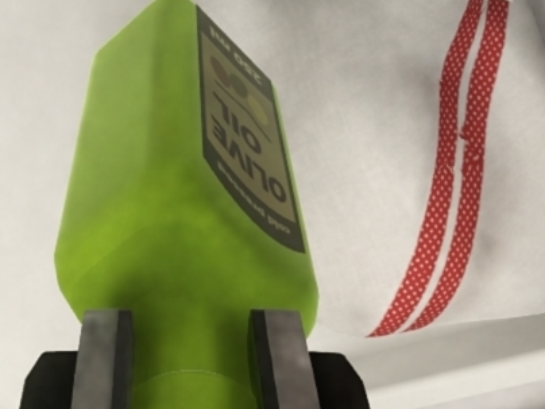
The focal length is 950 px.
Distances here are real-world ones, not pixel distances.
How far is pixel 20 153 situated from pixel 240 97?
157 mm

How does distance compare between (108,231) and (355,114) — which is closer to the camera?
(108,231)

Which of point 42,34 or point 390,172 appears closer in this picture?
point 390,172

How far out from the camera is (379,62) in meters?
0.273

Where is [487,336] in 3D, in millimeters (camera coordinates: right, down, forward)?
(78, 48, 365)

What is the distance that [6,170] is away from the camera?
1.071 feet

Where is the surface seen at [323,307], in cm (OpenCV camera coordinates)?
(1.5, 3.1, 30.0)

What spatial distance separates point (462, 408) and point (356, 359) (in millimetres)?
59

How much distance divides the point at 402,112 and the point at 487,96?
0.118 ft

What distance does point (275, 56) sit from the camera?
0.907 feet

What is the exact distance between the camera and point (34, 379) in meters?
0.122

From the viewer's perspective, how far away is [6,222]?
0.337 metres

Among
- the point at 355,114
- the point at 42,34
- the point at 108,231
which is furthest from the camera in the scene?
the point at 42,34

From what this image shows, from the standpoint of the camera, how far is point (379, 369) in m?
0.366

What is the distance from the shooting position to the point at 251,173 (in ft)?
0.538

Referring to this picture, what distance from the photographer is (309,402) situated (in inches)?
4.58

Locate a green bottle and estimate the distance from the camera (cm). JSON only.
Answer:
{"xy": [203, 242], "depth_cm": 13.7}

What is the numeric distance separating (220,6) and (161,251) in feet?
0.488
